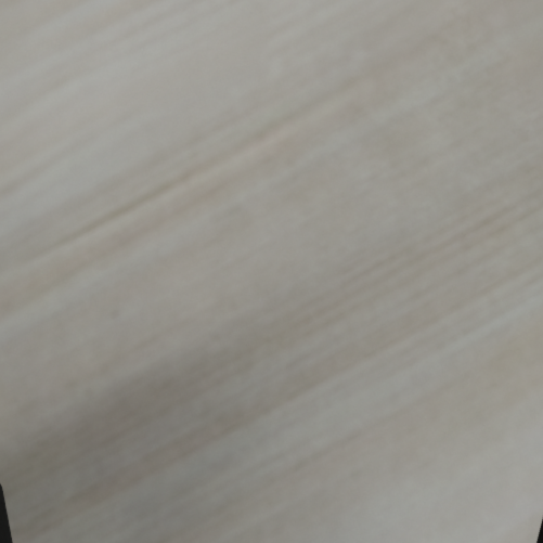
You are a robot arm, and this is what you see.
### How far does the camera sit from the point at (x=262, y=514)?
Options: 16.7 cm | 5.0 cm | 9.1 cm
16.7 cm

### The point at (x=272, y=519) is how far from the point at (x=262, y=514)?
0.2 cm.

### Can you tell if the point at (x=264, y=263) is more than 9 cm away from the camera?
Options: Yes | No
Yes

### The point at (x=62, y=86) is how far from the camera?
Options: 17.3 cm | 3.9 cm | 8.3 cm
17.3 cm

